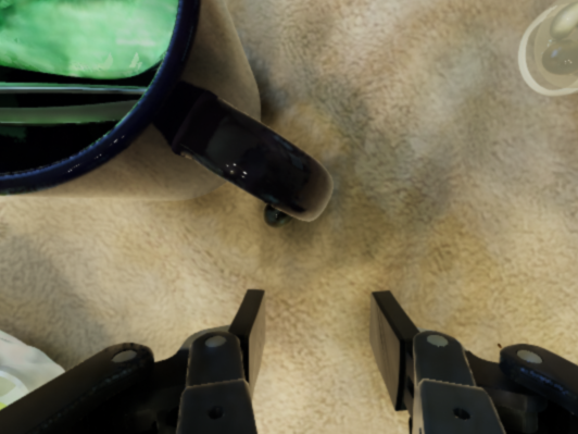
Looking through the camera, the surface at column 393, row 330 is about 9.6 centimeters away.
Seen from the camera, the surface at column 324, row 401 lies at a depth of 16.2 centimeters.
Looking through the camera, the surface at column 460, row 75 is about 15.1 centimeters away.
